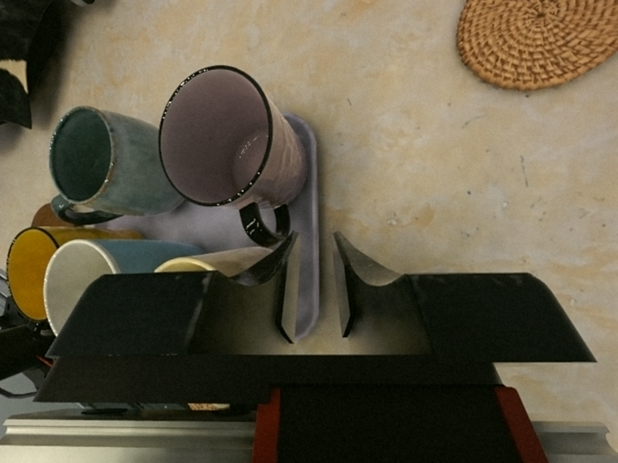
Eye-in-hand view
Query: What's the z-distance of the purple cup @ [220, 145] from the camera, in metres? Number only.
Result: 0.201
Query: dist the purple cup @ [220, 145] to the grey green cup @ [83, 149], in metres? Number only.
Result: 0.138
Query: Estimate the purple cup @ [220, 145]'s real width, not how big it looks in the image. Give it in metres. Number only.
Result: 0.078
